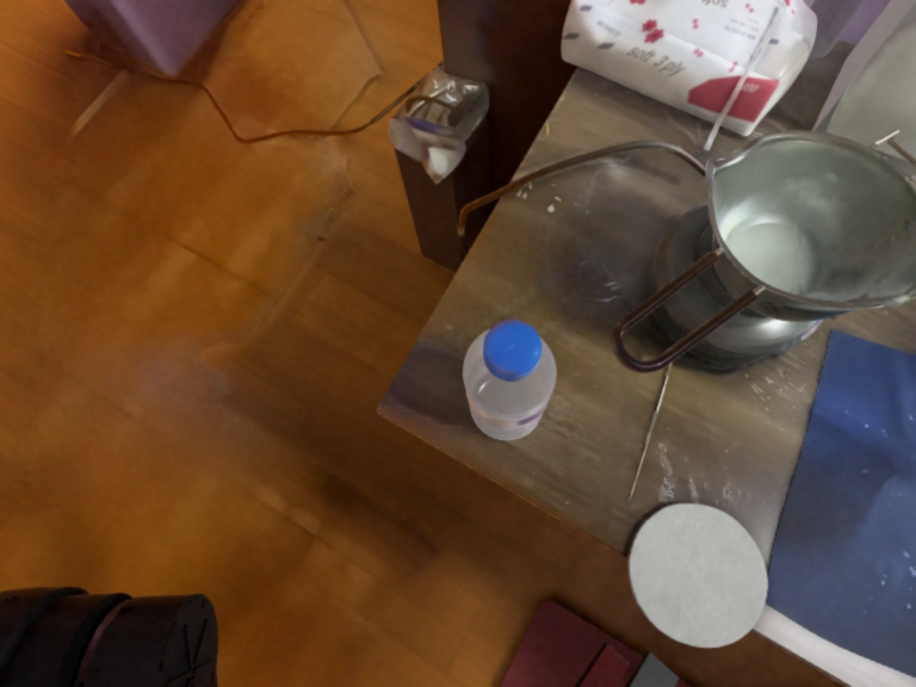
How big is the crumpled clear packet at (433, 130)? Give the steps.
True span: about 16.7 cm
Edge pixels: (410, 158), (475, 81)
Apparent span = sqrt((475 - 410)^2 + (158 - 81)^2) = 101 px
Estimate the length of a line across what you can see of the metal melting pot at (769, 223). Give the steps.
True span: about 11.9 cm
Edge pixels: (735, 151), (781, 320)
Apparent span = sqrt((781 - 735)^2 + (320 - 151)^2) = 175 px
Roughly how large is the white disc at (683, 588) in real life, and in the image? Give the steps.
True span: about 10.2 cm
Edge pixels: (650, 622), (744, 528)
Apparent span = sqrt((744 - 650)^2 + (622 - 528)^2) = 133 px
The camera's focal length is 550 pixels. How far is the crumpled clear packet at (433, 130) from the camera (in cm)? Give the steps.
Depth = focal length * true span / apparent span = 550 * 16.7 / 101 = 90.9 cm
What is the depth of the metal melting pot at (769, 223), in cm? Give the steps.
Depth = focal length * true span / apparent span = 550 * 11.9 / 175 = 37.4 cm
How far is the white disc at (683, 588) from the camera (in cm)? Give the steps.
Depth = focal length * true span / apparent span = 550 * 10.2 / 133 = 42.2 cm
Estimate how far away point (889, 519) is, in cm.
42.1
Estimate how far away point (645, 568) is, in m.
0.42
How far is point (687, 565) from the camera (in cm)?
41.5
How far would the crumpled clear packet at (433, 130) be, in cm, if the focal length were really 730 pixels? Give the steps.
Depth = focal length * true span / apparent span = 730 * 16.7 / 101 = 120.7 cm
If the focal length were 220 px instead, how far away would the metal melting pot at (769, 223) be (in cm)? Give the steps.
Depth = focal length * true span / apparent span = 220 * 11.9 / 175 = 15.0 cm
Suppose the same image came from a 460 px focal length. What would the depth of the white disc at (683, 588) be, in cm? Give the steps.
Depth = focal length * true span / apparent span = 460 * 10.2 / 133 = 35.3 cm
